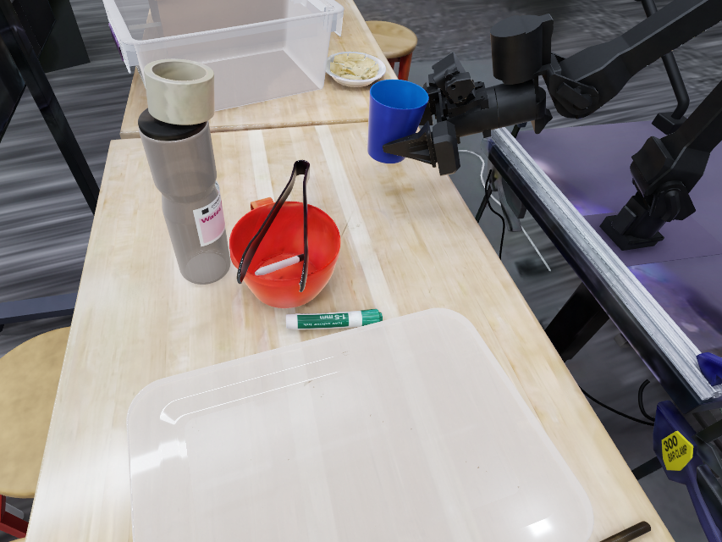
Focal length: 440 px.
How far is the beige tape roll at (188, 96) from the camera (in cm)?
41.4
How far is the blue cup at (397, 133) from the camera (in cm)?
61.8
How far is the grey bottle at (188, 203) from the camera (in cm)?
50.6
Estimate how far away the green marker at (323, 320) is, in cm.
54.4
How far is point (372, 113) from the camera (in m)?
0.619
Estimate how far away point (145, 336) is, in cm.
54.2
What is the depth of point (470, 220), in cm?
69.6
